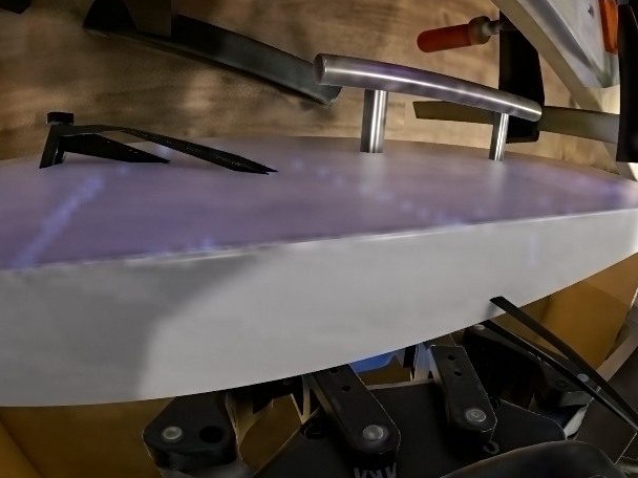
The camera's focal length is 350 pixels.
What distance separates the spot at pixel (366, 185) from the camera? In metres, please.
The spot at pixel (366, 185) sits about 0.07 m away.
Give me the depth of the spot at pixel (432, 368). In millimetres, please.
Looks like 99 mm.
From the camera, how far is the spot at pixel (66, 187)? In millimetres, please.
It's about 59 mm away.
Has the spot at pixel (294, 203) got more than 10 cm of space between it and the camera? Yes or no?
no
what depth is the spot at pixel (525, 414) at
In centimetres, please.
About 8 cm from the camera.
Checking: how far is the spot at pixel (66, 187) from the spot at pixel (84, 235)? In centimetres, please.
Straight line: 4 cm.
